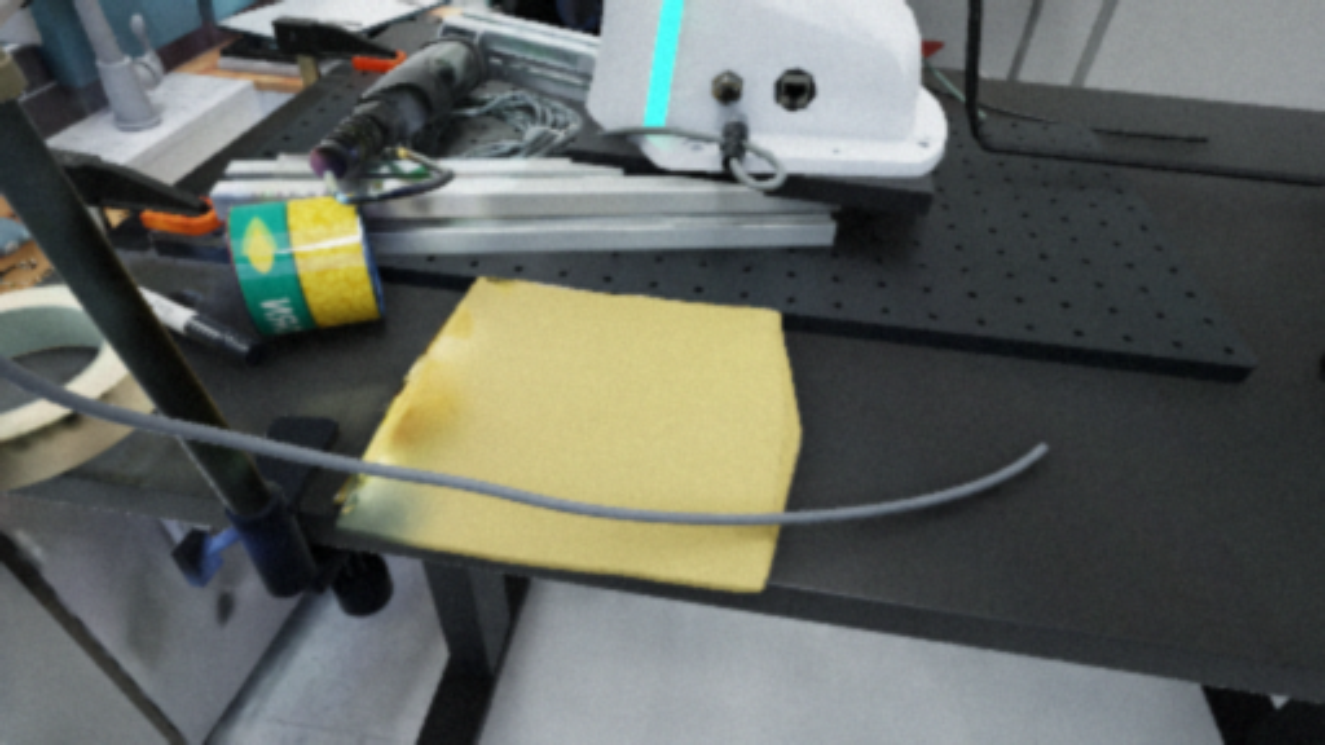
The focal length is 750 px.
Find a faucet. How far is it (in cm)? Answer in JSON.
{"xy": [94, 14], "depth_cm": 82.3}
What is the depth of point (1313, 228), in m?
0.52
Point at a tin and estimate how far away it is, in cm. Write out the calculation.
Position in the image: (332, 265)
Endpoints: (234, 274), (372, 252)
Span in pixels = sqrt((372 - 234)**2 + (274 - 252)**2) = 140 px
True span ~ 6.4 cm
Distance from the camera = focal length * true span / span in pixels = 750 * 6.4 / 140 = 34.3 cm
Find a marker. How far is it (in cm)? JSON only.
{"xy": [247, 353], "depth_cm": 35.8}
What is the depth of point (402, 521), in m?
0.28
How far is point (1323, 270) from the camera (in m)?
0.48
